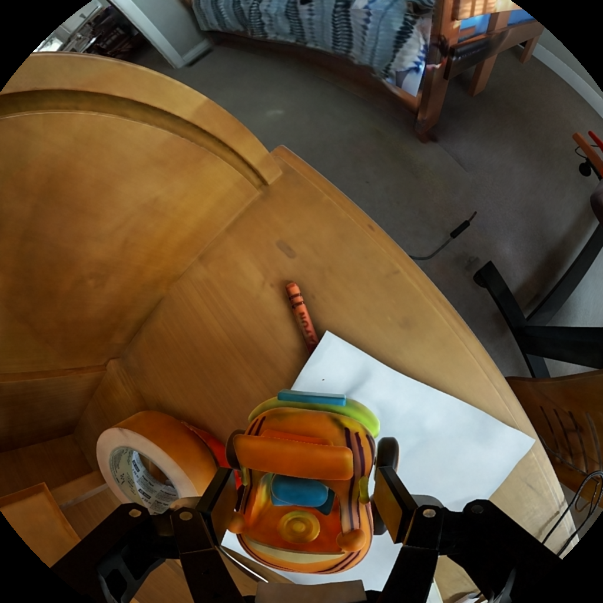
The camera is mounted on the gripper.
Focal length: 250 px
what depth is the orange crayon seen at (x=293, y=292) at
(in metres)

Approx. 0.186 metres.

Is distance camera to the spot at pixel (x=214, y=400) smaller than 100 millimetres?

No.

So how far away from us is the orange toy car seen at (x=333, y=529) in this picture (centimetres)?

Approx. 9.2 centimetres.

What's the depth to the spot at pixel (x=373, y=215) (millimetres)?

Approx. 901 millimetres.

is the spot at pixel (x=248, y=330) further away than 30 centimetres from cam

No.

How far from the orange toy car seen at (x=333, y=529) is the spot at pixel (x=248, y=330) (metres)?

Approx. 0.156 metres.

